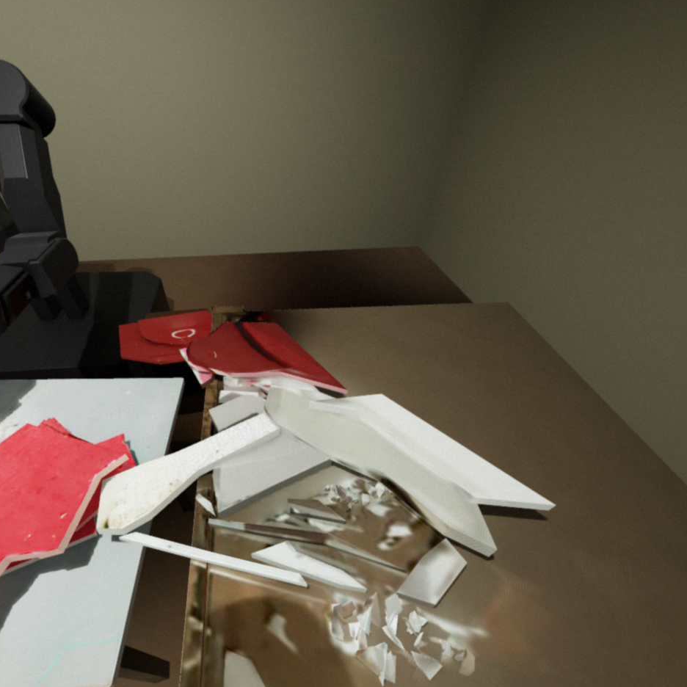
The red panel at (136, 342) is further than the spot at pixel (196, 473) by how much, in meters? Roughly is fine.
0.5

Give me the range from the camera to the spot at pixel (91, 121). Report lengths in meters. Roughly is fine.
1.6

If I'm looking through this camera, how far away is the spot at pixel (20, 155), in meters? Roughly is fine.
0.7

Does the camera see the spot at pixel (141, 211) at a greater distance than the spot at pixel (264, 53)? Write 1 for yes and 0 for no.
1

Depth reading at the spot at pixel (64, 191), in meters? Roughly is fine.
1.7

